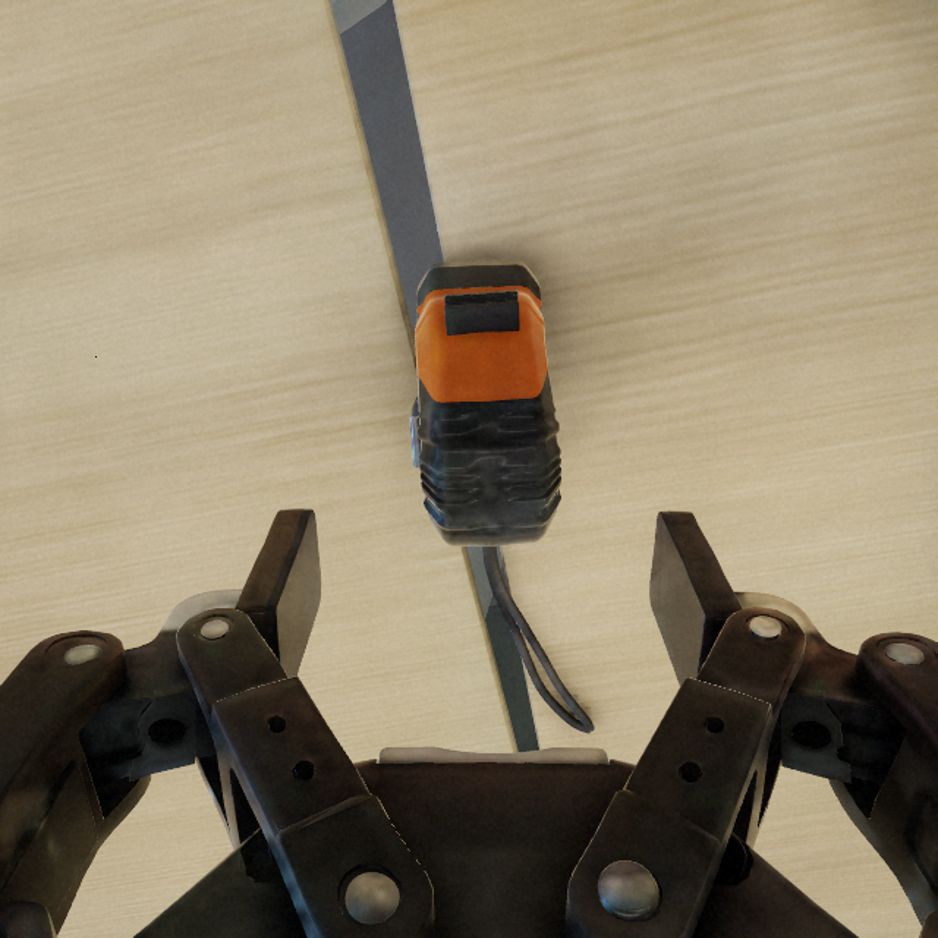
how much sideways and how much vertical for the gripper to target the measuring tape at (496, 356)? right by 0.3 centimetres; up by 2.6 centimetres
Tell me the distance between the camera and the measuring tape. 20.4 centimetres
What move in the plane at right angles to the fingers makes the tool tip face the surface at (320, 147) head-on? left by 4.5 centimetres; up by 6.9 centimetres
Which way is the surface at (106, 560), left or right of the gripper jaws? left
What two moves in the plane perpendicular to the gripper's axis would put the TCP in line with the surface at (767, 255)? right by 8.5 centimetres; up by 3.8 centimetres
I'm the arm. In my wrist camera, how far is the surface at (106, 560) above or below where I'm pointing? down by 6.7 centimetres
